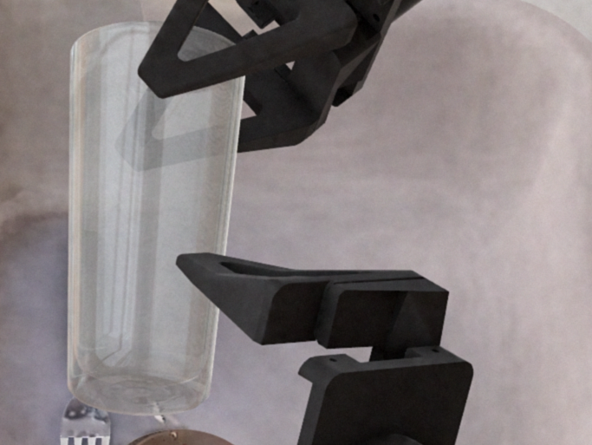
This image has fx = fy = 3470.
* **point (328, 3) range from camera:** 4.3 feet.
* **the fork at (94, 422) vs point (333, 308) farther:** The fork at (94, 422).
* **point (159, 10) camera distance:** 5.2 feet.
